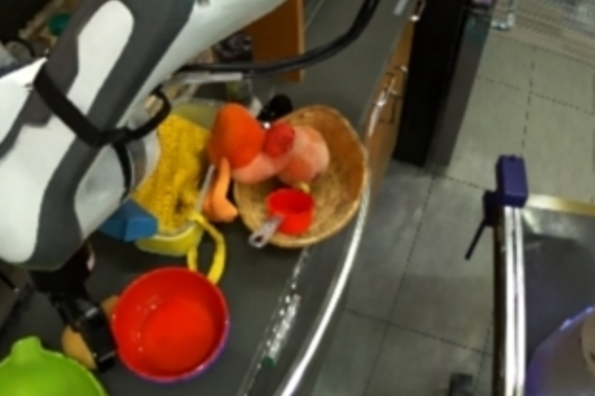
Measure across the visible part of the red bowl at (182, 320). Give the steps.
Actual size ≈ 13.6 cm
Opposite edges: (169, 267), (169, 380)
Size in the image = 380 - 267 = 113 px
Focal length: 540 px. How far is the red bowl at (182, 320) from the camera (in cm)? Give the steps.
Distance = focal length · actual size / size in the image = 540 · 13.6 / 113 = 65.0 cm
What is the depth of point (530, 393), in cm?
59.6
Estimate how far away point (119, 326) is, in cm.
61.7
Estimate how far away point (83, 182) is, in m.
0.325
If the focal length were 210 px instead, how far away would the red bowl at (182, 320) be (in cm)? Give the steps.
Distance = focal length · actual size / size in the image = 210 · 13.6 / 113 = 25.3 cm
